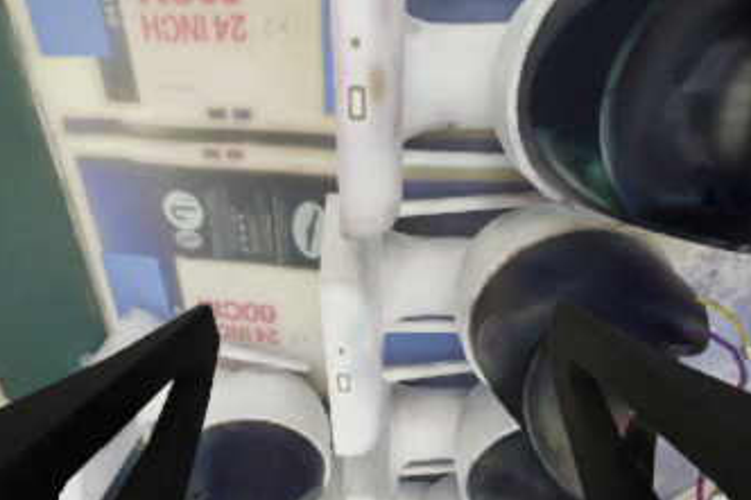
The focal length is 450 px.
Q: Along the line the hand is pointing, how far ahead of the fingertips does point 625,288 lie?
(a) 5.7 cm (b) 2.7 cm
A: a
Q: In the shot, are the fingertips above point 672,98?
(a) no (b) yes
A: a
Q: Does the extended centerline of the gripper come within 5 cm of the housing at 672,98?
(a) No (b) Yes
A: a
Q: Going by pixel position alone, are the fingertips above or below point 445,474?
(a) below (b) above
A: b
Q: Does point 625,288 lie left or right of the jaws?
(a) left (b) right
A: b
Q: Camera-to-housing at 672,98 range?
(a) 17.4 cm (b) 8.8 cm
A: a
